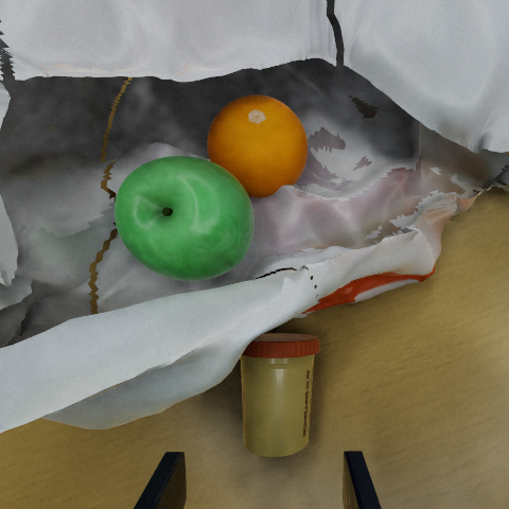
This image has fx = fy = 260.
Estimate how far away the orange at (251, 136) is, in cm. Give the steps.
Physical span: about 7.1 cm
Opposite edges: (221, 108), (298, 179)
Span in pixels = sqrt((298 - 221)^2 + (179 - 108)^2) = 105 px
Distance = focal length * physical span / span in pixels = 260 * 7.1 / 105 = 17.6 cm
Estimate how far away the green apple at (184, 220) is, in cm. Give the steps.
Physical span: about 7.1 cm
Opposite edges: (184, 156), (184, 281)
Span in pixels = 281 - 156 = 125 px
Distance = focal length * physical span / span in pixels = 260 * 7.1 / 125 = 14.8 cm
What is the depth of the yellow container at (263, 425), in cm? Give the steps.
Physical span: about 3.7 cm
Opposite edges: (243, 406), (310, 405)
Span in pixels = sqrt((310 - 243)^2 + (406 - 405)^2) = 67 px
Distance = focal length * physical span / span in pixels = 260 * 3.7 / 67 = 14.4 cm
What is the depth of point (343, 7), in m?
0.149
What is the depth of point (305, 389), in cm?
14.2
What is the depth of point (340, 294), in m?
0.180
